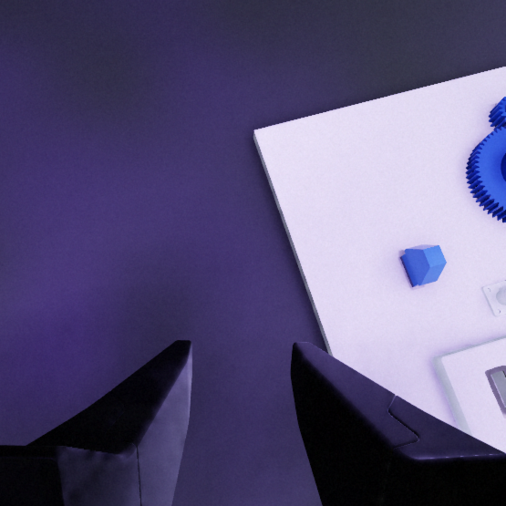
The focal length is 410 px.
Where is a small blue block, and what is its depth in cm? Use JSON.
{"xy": [427, 259], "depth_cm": 20.9}
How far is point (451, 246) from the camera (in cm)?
23.8
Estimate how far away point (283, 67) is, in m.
0.28
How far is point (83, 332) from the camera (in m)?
0.23
